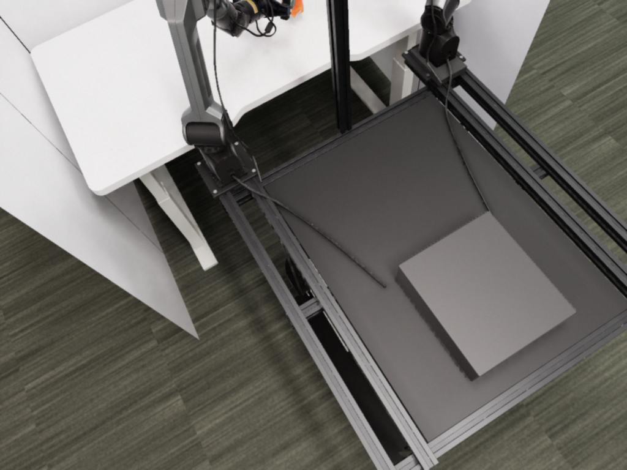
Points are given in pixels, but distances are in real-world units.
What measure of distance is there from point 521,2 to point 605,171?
3.087ft

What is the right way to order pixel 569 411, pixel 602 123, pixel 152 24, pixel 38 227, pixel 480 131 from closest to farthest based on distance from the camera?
pixel 38 227 → pixel 480 131 → pixel 152 24 → pixel 569 411 → pixel 602 123

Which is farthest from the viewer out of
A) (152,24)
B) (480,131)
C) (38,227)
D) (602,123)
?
(602,123)

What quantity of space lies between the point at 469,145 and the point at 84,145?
996 millimetres

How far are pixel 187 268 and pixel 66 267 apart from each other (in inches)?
20.30

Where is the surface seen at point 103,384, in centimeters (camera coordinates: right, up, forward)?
(-77.3, -54.8, 173.9)

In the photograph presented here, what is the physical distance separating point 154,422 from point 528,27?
1.734 metres

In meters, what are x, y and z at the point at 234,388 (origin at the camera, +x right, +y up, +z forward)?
(-0.283, -0.547, 1.689)

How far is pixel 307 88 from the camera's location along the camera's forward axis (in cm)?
223.5

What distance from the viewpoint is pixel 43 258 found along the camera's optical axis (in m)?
1.983

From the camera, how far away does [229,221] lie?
1975mm

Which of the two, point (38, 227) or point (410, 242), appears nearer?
point (38, 227)

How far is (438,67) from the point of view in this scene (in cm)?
119.5

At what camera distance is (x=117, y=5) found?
1490 mm

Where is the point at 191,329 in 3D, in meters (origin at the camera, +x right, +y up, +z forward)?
(-0.443, -0.343, 1.717)

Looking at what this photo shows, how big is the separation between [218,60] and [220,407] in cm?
115.1

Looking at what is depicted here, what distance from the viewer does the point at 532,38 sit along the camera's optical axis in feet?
4.386

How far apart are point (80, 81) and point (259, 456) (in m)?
1.302

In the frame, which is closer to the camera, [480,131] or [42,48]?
[480,131]

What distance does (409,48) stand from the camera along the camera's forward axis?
161.2 centimetres

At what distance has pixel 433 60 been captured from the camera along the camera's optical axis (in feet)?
3.907

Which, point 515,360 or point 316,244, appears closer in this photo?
point 515,360

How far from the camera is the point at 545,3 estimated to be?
1.240 meters
